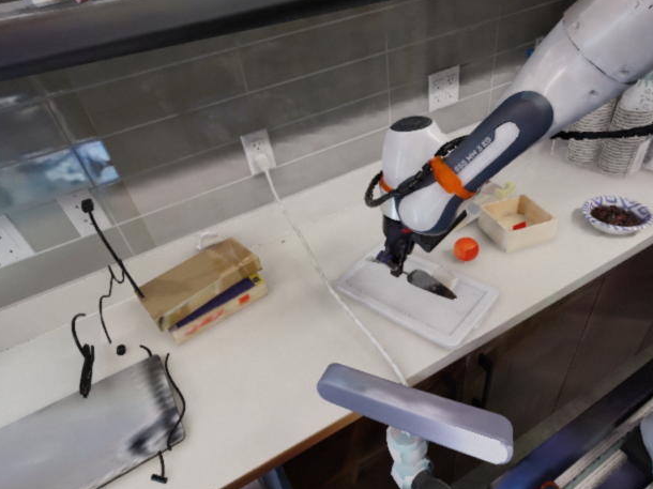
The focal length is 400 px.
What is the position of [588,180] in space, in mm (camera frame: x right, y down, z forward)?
(776, -191, 1198)

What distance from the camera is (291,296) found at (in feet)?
3.242

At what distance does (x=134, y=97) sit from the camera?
855mm

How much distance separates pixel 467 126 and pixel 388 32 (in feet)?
1.517

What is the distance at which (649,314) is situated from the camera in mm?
1349

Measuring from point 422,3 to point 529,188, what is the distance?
608 mm

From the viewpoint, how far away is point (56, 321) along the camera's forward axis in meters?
1.006

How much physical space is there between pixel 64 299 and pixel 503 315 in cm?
104.3

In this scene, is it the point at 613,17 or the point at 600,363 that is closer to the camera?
the point at 613,17

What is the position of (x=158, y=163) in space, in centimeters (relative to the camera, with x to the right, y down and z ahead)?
(-40.3, -19.5, 94.7)

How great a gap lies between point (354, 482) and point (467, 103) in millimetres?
1151

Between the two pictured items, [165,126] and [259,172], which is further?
[259,172]

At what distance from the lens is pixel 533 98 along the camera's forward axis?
0.450 metres

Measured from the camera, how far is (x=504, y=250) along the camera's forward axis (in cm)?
100.5

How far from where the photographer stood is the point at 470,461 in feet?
4.119

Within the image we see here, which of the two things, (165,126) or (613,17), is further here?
(165,126)

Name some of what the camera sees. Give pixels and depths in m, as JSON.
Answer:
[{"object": "laptop", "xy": [19, 482], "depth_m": 0.696}, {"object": "wooden box", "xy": [499, 214], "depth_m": 1.097}, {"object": "brown cardboard box", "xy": [178, 283], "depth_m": 0.951}, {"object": "cupboard door", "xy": [614, 319], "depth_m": 1.212}, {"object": "spatula", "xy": [421, 275], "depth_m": 0.854}]

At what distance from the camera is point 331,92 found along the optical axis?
106.4 cm
